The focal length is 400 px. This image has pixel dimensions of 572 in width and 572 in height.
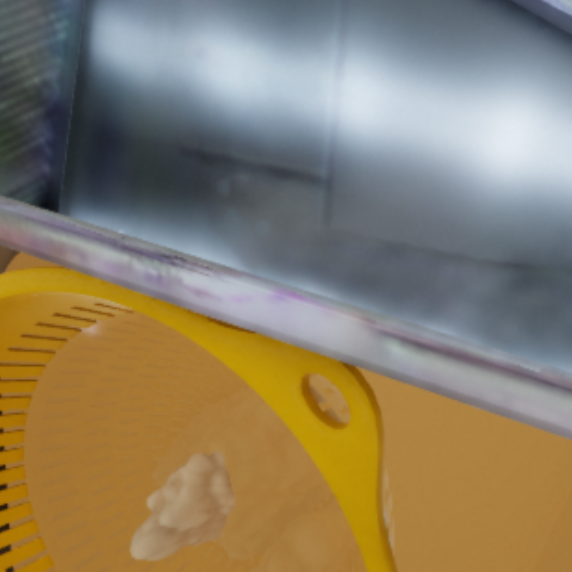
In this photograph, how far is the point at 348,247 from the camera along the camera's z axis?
0.763ft

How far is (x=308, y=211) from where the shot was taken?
24.6cm

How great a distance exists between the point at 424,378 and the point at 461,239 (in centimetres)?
14.7

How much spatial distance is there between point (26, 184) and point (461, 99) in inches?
9.99

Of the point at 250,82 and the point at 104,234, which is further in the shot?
the point at 250,82

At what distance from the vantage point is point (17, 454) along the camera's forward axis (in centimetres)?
23.2

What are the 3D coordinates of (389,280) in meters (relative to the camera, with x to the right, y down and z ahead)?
(0.060, -0.001, 0.219)

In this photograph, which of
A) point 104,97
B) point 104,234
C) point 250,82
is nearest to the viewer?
point 104,234

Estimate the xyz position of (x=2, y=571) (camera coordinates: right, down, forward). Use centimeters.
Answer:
(-13.5, 14.6, 22.0)

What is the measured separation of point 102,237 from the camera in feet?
0.380

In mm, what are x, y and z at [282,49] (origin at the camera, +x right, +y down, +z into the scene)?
(7, -117, 253)

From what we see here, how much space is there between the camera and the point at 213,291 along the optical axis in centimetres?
9.9

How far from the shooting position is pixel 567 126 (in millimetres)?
175

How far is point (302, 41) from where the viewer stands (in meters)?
0.247

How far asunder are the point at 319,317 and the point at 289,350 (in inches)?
0.98

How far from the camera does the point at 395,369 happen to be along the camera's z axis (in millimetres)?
77

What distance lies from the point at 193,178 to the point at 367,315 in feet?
0.734

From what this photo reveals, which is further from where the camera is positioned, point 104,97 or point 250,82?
point 104,97

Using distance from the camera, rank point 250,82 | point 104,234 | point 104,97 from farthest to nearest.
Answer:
1. point 104,97
2. point 250,82
3. point 104,234

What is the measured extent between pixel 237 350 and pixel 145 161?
0.217 meters

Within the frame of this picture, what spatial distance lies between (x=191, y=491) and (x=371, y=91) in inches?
8.14

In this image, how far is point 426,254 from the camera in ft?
0.685
